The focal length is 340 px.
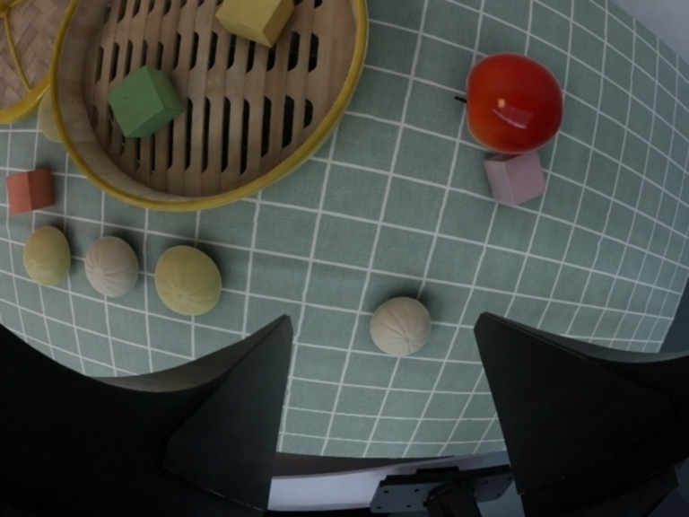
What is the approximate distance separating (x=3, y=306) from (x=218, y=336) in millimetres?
299

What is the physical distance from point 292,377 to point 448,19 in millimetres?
338

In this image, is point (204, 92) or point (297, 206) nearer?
point (204, 92)

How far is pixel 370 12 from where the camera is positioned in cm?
21.1

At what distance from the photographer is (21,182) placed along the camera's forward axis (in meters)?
0.193

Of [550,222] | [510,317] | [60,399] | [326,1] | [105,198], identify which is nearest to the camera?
[60,399]

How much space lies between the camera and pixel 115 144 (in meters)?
0.203

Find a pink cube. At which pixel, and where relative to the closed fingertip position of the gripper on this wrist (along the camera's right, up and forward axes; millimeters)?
[526, 172], offset (118, 88, 95)

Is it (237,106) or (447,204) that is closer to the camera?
(237,106)

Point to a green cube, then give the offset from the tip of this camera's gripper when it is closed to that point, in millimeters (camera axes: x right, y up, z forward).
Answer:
(147, 86), offset (-136, 129, 36)

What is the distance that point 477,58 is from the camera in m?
0.226

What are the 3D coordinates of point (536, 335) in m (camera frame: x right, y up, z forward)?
(0.055, -0.022, 0.086)

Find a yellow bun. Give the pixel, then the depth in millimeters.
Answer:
(195, 290), 231 millimeters

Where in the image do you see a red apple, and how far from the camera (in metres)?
(514, 83), 0.167 metres

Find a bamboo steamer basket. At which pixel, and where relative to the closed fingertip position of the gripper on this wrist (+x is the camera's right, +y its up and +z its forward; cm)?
(81,81), offset (-21.9, 16.1, 5.3)

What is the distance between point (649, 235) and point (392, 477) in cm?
42.5

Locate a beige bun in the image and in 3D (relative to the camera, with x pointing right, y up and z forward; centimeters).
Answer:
(396, 319), at (3.9, -4.6, 25.3)

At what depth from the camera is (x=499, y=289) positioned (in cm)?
28.7

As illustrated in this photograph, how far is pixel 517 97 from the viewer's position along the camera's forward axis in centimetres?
16.9

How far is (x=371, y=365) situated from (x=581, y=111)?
0.311 metres

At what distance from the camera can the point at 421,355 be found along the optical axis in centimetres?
30.4

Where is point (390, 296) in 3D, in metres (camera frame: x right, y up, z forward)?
(0.039, -0.032, 0.282)

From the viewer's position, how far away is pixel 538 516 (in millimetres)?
70
